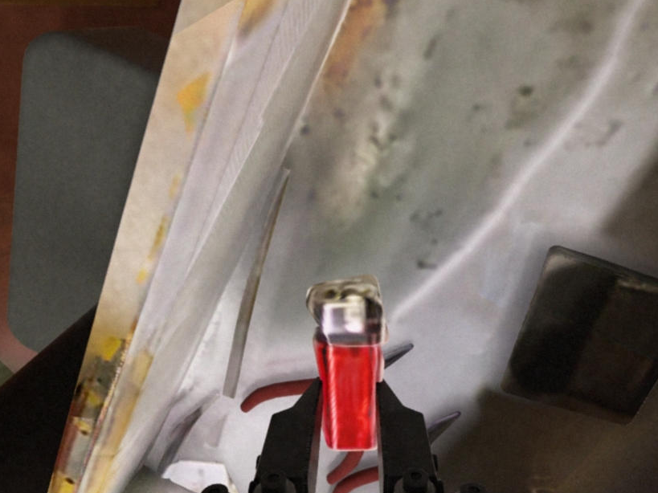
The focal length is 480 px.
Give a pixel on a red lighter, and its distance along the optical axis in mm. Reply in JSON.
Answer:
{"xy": [341, 355], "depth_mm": 164}

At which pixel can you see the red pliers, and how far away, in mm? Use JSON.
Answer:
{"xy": [263, 392], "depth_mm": 310}

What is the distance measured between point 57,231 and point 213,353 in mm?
561

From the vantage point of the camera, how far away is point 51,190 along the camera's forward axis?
73.2 cm

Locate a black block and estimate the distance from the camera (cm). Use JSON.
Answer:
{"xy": [593, 313], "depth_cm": 21.8}

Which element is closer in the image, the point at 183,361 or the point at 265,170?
the point at 265,170

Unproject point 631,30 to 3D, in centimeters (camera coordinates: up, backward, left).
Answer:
(8.5, -18.5, -11.9)

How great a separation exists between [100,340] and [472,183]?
7.26 inches

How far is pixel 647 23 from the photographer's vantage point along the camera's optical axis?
0.598 feet

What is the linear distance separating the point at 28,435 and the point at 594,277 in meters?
0.457

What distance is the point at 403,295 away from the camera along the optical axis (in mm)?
262

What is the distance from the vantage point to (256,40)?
0.133 m

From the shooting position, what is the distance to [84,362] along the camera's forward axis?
0.231 metres

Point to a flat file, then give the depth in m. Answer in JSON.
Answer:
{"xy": [251, 287], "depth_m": 0.286}

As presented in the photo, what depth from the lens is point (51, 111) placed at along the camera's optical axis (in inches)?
26.57

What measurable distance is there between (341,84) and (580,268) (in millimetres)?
139

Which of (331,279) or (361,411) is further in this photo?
(331,279)

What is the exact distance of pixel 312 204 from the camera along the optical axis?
25.9 cm

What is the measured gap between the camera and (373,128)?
0.763ft

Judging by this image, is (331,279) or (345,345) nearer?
(345,345)

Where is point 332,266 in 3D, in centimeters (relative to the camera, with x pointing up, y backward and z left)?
(-1.1, -27.0, -0.2)
